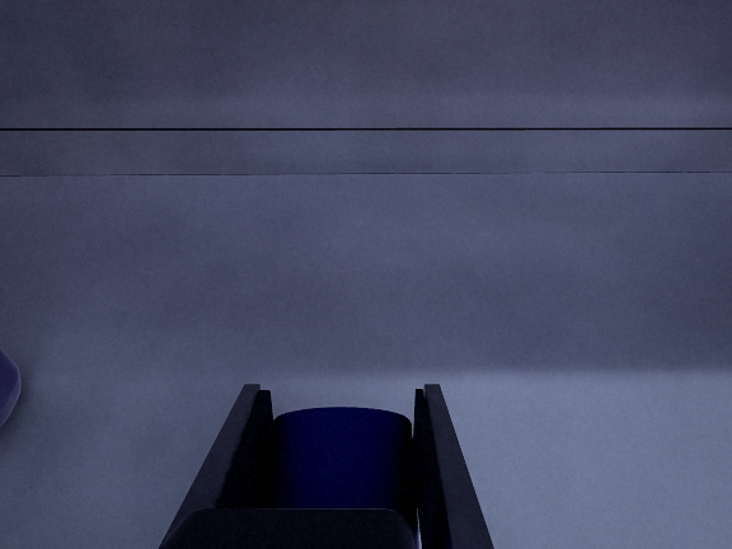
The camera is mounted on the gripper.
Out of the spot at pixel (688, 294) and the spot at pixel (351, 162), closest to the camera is the spot at pixel (688, 294).
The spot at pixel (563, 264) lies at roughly 0.30 meters from the camera.
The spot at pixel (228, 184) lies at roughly 0.36 meters from the camera.
